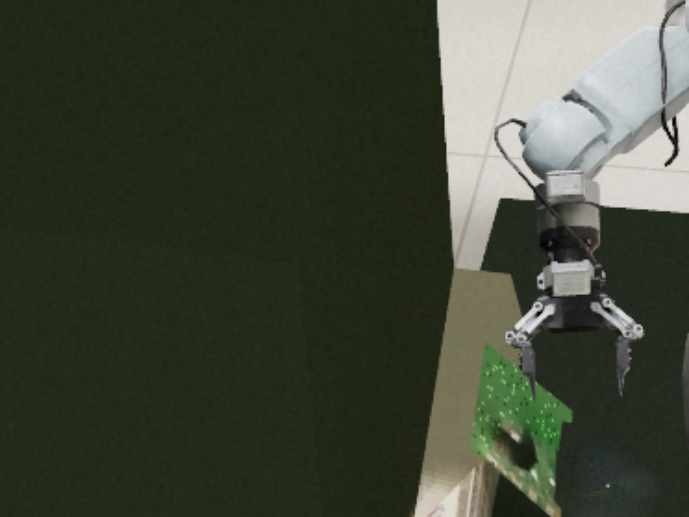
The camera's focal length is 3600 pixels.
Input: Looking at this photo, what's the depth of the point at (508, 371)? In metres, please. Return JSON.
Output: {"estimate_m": 4.54}
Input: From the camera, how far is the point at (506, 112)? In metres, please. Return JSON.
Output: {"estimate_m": 5.09}
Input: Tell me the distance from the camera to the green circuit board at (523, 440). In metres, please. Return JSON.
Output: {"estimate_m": 4.48}
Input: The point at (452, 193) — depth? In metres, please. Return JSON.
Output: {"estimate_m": 4.96}
